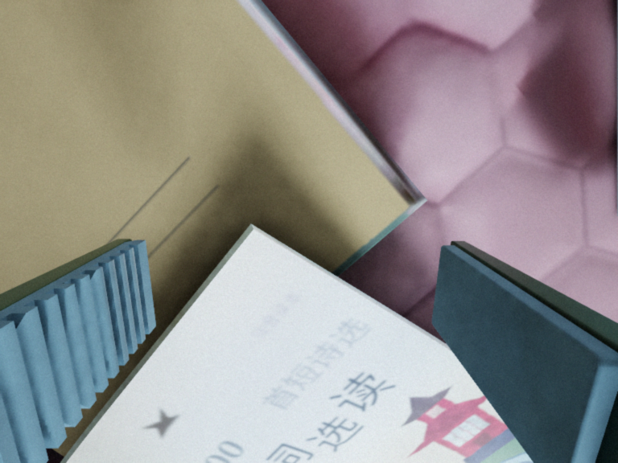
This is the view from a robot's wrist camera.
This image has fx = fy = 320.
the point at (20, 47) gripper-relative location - left by 87mm; up by 65mm; forward by 38mm
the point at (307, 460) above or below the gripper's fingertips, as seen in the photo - below
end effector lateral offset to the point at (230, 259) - left by 19mm
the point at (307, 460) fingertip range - 117mm
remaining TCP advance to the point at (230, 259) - 14mm
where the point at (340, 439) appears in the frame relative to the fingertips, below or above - below
